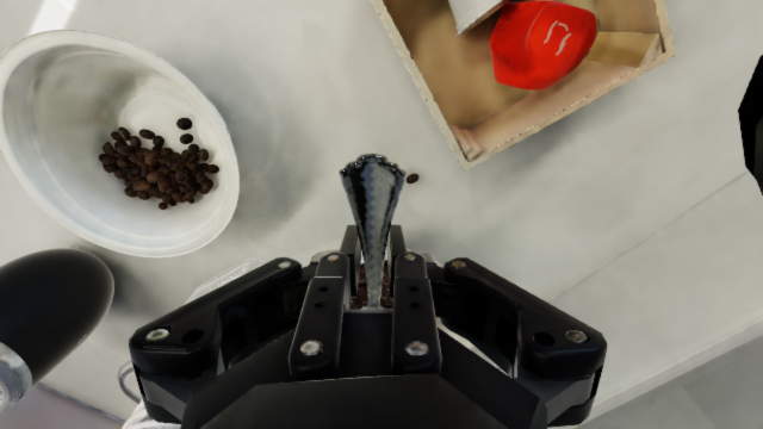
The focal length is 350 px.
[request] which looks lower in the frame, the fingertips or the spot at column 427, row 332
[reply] the spot at column 427, row 332
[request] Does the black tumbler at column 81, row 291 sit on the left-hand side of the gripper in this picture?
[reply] yes
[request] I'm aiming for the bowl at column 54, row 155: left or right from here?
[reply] left
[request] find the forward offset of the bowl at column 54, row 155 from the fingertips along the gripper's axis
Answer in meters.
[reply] 0.083
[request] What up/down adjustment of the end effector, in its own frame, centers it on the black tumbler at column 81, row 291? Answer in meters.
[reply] 0.083 down
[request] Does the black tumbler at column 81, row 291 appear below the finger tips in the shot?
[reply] yes
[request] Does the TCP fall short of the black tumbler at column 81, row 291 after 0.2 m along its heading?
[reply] no
